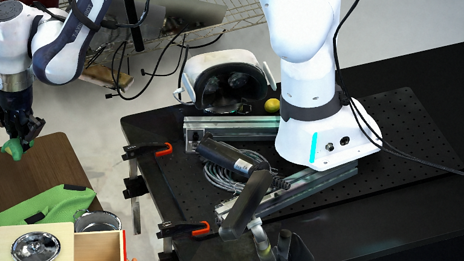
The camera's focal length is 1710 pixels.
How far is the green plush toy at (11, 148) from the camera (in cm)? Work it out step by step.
True span: about 4.8 cm
Endpoints: (8, 140), (18, 161)
Span in the image = sqrt((18 - 8)^2 + (161 - 140)^2) = 23 px
Distance = focal length * true span / span in the image = 1710 * 4.8 / 23 = 356.9 cm
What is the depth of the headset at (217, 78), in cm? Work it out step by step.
True span: about 19.2 cm
Endpoints: (183, 84), (269, 70)
Span in the image = sqrt((269 - 183)^2 + (84 - 70)^2) = 87 px
Distance = focal length * true span / span in the image = 1710 * 19.2 / 87 = 377.4 cm
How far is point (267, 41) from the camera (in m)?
5.217
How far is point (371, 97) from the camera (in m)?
3.793
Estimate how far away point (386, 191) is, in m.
3.561
